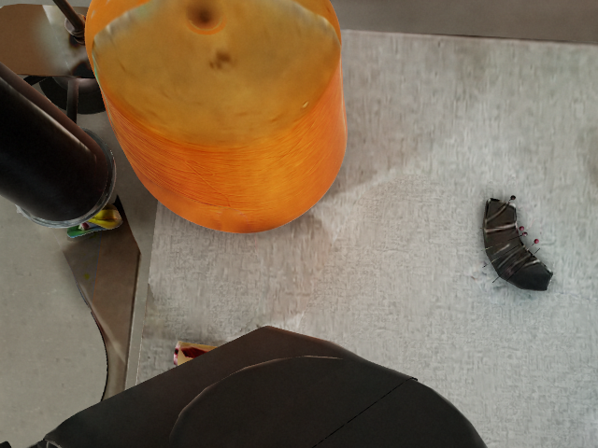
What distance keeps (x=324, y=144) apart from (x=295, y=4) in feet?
0.30

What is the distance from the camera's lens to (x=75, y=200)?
0.42m

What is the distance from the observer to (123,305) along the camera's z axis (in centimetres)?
47.2

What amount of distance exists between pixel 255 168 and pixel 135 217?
19.0 centimetres

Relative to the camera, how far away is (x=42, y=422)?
455 mm

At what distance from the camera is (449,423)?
0.14 meters

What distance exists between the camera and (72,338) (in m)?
0.47

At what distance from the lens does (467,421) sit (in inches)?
5.53

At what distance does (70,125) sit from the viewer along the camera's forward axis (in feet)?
1.28

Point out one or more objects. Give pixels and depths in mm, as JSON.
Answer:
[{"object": "black curved pincushion", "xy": [498, 240], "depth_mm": 452}]

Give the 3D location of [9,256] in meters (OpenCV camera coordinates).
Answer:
(-0.233, 0.026, 0.482)

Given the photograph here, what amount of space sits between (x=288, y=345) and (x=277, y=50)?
0.17 metres

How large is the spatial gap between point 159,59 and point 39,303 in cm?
26.8

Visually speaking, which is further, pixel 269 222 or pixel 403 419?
pixel 269 222

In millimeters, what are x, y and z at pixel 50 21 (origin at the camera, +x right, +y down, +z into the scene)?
(-195, -160, 470)

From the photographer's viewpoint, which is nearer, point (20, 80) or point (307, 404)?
point (307, 404)

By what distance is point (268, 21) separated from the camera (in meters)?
0.30

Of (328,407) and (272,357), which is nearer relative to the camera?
(328,407)
